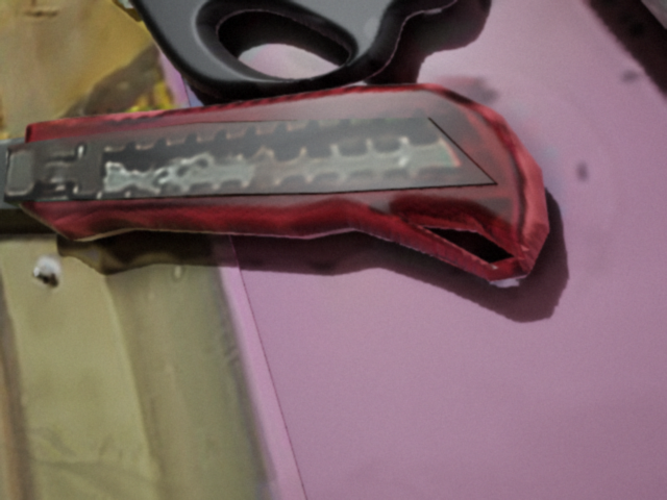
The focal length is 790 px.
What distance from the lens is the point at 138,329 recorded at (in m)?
0.20

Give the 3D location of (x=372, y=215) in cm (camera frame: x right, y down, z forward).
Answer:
(0.9, -0.8, 17.1)

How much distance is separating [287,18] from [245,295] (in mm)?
75

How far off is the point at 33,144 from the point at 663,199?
5.98 inches

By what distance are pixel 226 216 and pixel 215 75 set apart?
0.126 ft

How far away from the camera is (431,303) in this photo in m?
0.18

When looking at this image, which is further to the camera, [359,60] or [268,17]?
[268,17]

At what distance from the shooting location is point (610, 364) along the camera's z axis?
0.17 meters

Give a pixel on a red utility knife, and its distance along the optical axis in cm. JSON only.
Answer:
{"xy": [326, 186], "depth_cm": 17.5}

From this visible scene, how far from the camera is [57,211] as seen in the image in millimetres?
195

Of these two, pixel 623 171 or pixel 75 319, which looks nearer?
pixel 623 171

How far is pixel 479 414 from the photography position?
17.3 cm

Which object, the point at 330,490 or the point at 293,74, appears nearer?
the point at 330,490

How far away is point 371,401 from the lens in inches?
7.12

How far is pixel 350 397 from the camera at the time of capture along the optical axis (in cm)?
18.2

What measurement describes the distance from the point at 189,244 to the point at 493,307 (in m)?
0.08

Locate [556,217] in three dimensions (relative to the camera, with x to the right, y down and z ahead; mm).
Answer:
(50, -7, 177)

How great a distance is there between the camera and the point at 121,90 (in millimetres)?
220
